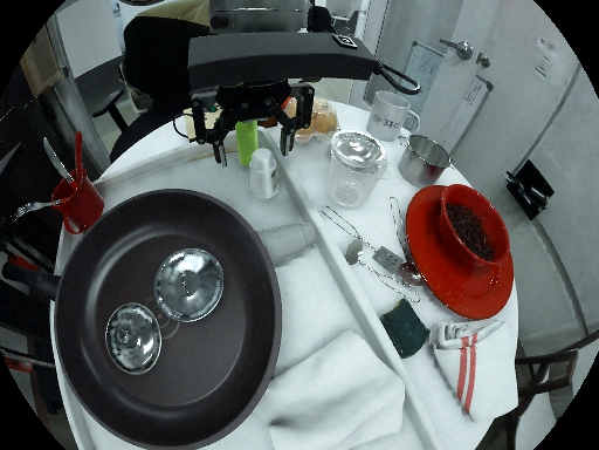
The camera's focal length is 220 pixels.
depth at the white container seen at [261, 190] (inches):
12.7
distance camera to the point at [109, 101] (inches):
27.6
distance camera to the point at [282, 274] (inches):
10.8
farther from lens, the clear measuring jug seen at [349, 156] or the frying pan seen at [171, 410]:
clear measuring jug
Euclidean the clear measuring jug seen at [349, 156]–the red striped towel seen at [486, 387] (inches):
15.8
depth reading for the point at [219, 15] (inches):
4.3
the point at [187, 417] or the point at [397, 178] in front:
point at [187, 417]
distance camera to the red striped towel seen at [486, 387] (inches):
6.4
